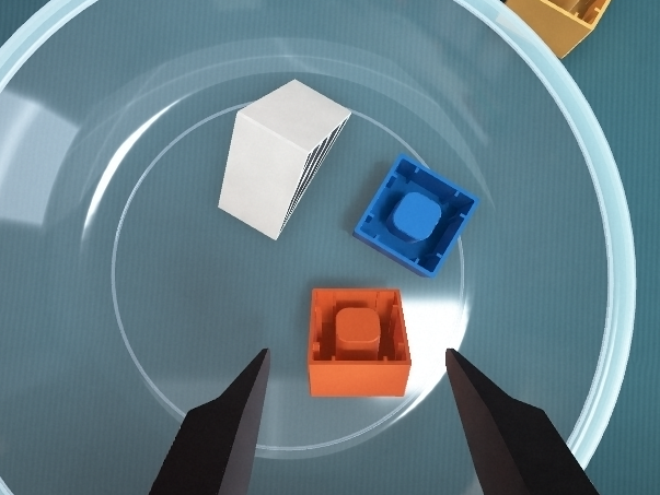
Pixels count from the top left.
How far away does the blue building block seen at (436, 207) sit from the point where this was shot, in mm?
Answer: Around 131 millimetres.
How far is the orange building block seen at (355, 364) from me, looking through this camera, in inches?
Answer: Close to 4.5 inches.
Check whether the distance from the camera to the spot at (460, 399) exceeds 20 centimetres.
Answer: No
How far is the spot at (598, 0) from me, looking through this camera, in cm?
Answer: 14.6 centimetres, roughly.
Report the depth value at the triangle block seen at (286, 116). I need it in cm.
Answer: The camera is 13.5 centimetres from the triangle block seen at (286, 116).
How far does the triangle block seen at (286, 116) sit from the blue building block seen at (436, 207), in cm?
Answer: 6.1 centimetres or so.
